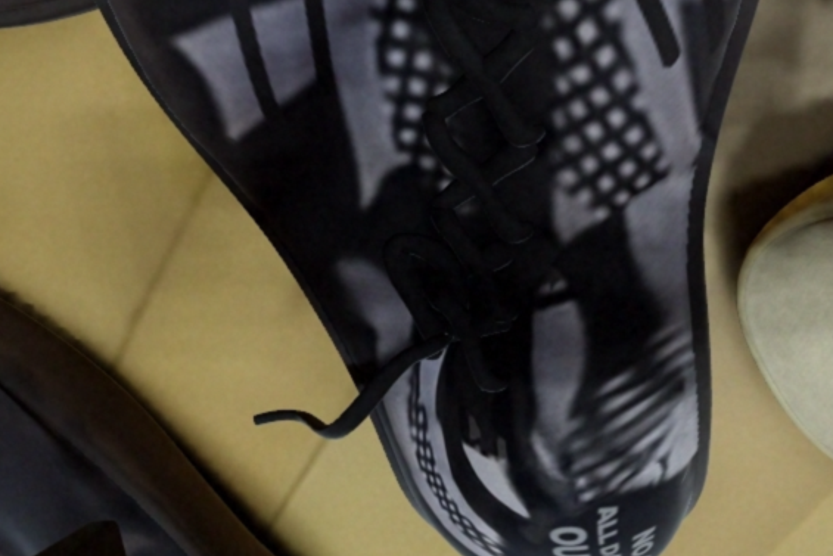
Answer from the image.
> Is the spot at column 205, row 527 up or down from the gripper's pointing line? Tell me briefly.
It's down in the gripper's frame.
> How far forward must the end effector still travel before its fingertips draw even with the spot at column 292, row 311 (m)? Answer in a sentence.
In the pointing direction, the distance still to close between the jaws and the spot at column 292, row 311 is 0.133 m.
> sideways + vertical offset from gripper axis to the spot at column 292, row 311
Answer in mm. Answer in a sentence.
Move the gripper 51 mm to the left and 39 mm down.
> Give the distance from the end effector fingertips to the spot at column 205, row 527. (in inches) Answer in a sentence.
The gap from the gripper tips to the spot at column 205, row 527 is around 6.3 in.
